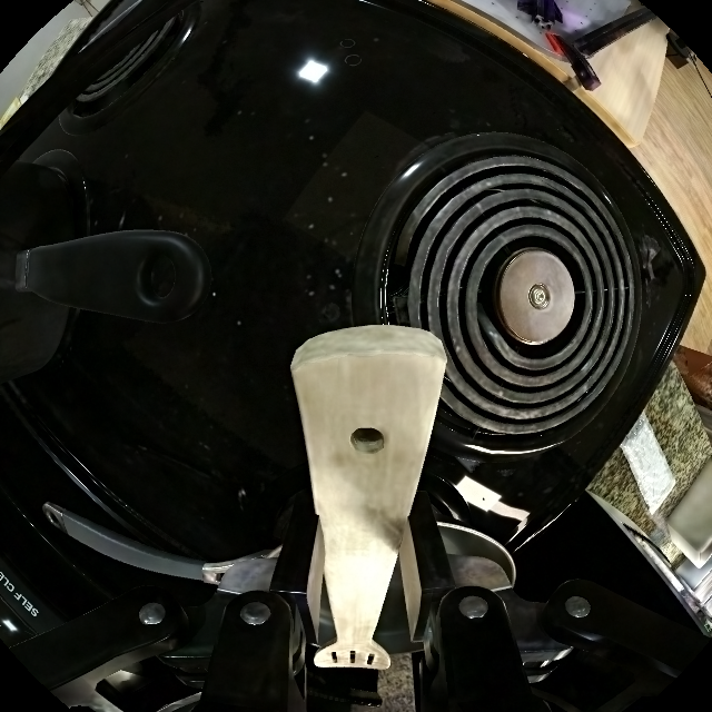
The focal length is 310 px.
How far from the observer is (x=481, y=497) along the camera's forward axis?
22.3cm

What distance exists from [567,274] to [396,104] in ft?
0.527

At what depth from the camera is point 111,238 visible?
83 millimetres

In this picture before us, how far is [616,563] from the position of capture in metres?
0.165

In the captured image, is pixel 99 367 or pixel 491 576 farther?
pixel 99 367

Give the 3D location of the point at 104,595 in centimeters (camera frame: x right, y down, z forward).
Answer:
(-23.6, 22.4, 16.1)

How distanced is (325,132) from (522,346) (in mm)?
218

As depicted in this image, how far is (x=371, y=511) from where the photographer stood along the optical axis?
6.8 centimetres

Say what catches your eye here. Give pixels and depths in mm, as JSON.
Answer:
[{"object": "stove burner coil", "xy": [544, 292], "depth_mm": 174}, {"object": "pale wooden utensil", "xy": [369, 500], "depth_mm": 66}]

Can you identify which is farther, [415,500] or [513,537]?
[513,537]

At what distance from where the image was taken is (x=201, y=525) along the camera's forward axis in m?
0.245

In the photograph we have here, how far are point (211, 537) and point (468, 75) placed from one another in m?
0.452

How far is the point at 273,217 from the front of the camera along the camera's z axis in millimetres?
183

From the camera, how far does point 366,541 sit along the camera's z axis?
0.075 m

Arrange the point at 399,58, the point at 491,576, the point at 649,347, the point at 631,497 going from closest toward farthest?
the point at 491,576
the point at 399,58
the point at 649,347
the point at 631,497

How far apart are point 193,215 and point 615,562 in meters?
0.448

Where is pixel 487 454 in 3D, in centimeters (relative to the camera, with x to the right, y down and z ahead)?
(9.7, 7.3, 21.0)

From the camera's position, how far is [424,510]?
7.1 cm
